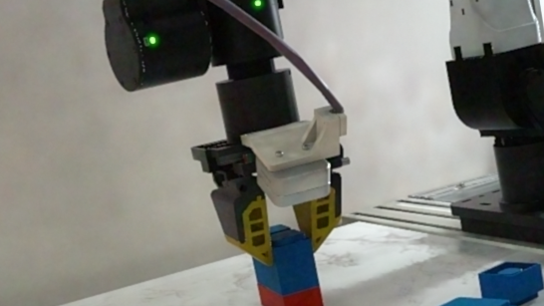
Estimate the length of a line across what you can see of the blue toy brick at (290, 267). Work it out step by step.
Physical size ≈ 5.0 cm
Edge pixels: (283, 231), (295, 293)
Size in the image = √((295 - 283)² + (293 - 231)²) = 63 px
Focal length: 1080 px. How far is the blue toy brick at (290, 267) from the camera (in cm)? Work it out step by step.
Distance = focal length × physical size / size in the image = 1080 × 5.0 / 63 = 85.7 cm
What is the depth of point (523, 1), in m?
0.894
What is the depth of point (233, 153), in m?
0.779
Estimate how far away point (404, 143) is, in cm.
126.0
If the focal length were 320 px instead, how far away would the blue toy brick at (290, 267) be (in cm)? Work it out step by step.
Distance = focal length × physical size / size in the image = 320 × 5.0 / 63 = 25.4 cm
